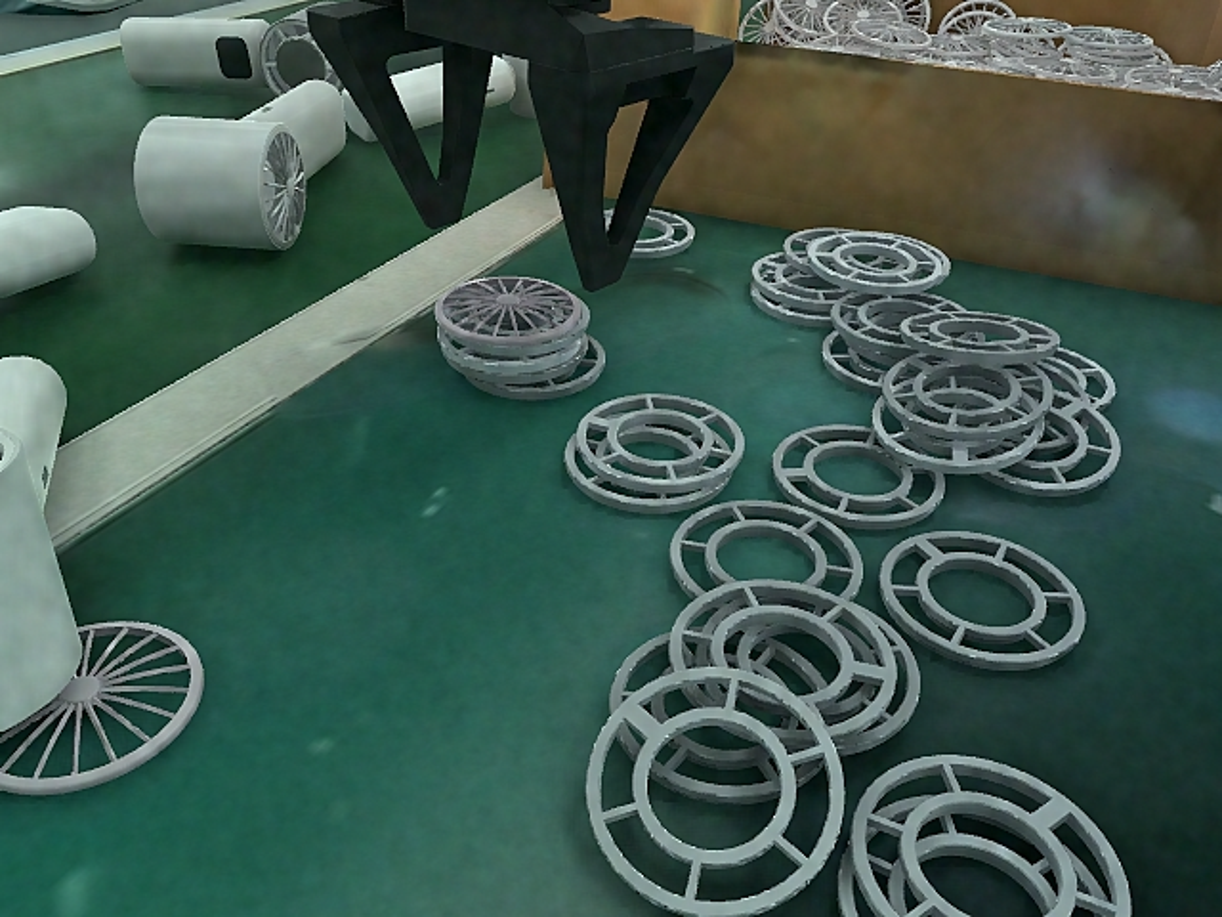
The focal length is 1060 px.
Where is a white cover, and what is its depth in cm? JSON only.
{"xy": [81, 700], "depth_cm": 23.9}
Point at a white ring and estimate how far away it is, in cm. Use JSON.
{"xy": [548, 394], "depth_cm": 36.4}
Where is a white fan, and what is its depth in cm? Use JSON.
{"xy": [201, 188], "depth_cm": 44.1}
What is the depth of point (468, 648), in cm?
26.4
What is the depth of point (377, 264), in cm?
46.7
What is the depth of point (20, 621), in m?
0.225
